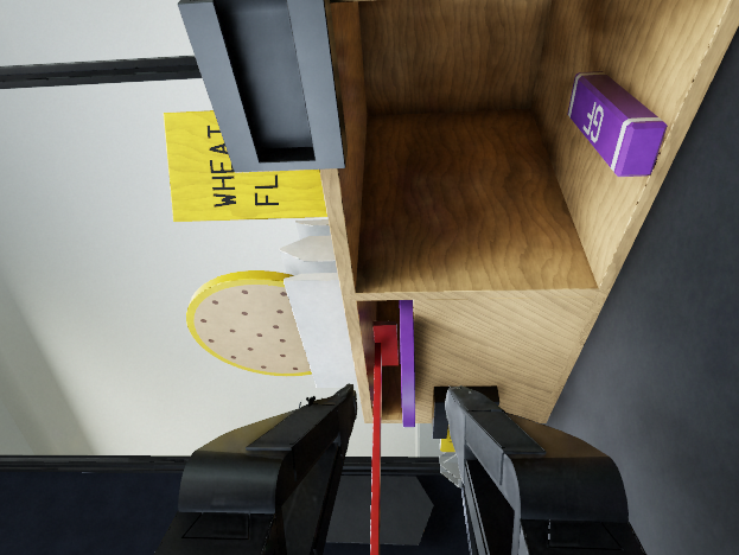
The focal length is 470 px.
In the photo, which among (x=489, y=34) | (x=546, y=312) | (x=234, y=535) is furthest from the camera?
(x=489, y=34)

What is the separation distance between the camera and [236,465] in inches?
3.70

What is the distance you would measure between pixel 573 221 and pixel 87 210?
195.9 centimetres

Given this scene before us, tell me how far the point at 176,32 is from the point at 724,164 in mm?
1672

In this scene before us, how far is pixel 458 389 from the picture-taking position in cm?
15.3

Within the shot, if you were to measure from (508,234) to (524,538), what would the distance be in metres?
0.185

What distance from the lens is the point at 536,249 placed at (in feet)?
0.787

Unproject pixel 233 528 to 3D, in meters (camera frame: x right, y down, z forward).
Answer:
(-0.025, 0.047, 0.088)

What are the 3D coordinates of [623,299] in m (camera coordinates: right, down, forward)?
(0.113, 0.010, 0.210)

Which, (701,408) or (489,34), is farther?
(489,34)

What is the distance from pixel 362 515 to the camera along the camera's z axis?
2.300 ft

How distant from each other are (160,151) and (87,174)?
30.8 centimetres

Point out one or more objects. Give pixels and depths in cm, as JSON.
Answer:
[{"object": "bar", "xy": [593, 114], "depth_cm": 19.0}, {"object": "red stick", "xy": [388, 331], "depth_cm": 28.3}]

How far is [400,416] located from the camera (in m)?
0.334

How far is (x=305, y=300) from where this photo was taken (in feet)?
0.890

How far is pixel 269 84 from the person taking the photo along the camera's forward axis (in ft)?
0.487

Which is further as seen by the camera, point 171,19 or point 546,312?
point 171,19

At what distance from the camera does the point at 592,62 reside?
222mm
